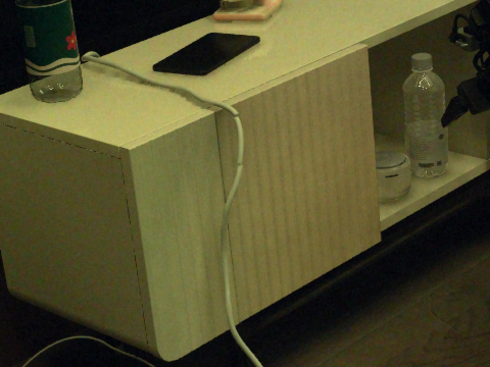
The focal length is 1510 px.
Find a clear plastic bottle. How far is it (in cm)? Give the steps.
Position in the image: (433, 145)
Edge pixels: (423, 70), (428, 177)
Apparent size = sqrt((428 - 423)^2 + (177 - 70)^2) = 107 px
Actual size ≈ 16.9 cm
Depth = focal length * actual size / apparent size = 1510 * 16.9 / 107 = 238.5 cm
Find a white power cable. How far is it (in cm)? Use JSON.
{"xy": [96, 59], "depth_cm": 205.8}
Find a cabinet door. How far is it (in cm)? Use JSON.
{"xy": [322, 179], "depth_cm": 206.1}
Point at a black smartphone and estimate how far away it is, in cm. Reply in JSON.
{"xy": [211, 50], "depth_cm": 207.8}
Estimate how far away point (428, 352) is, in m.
2.151
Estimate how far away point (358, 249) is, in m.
2.155
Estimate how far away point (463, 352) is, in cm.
214.2
